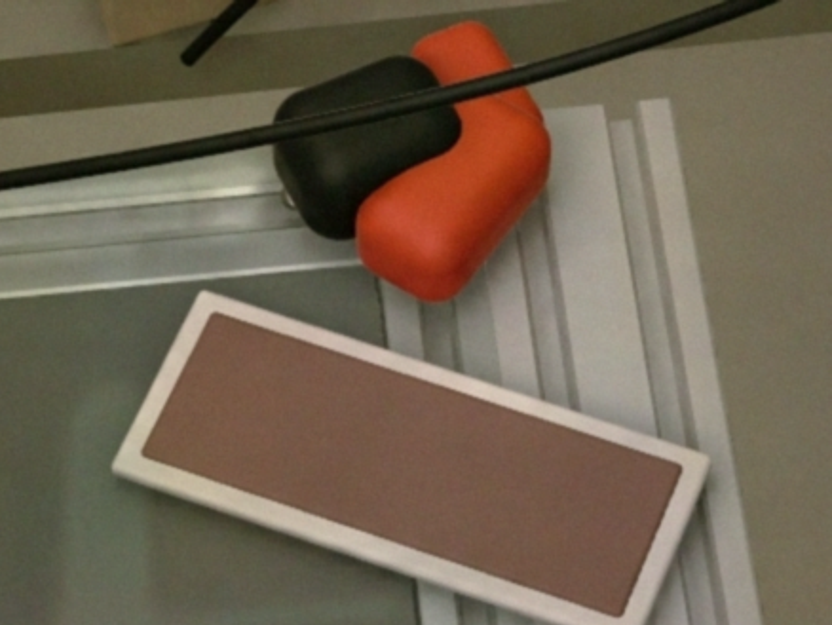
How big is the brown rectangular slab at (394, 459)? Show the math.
Real size ≈ 14.9 cm
Edges: (156, 377), (674, 555)
Size in pixels = sqrt((674 - 156)^2 + (555 - 377)^2) = 548 px
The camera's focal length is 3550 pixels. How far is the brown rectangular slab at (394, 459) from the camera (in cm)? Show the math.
Distance = focal length * real size / size in pixels = 3550 * 14.9 / 548 = 96.5 cm
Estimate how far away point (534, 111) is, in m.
0.99
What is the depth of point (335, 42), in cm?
109.0
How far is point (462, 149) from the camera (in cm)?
97.3
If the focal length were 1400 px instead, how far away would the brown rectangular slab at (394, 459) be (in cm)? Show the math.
Distance = focal length * real size / size in pixels = 1400 * 14.9 / 548 = 38.1 cm
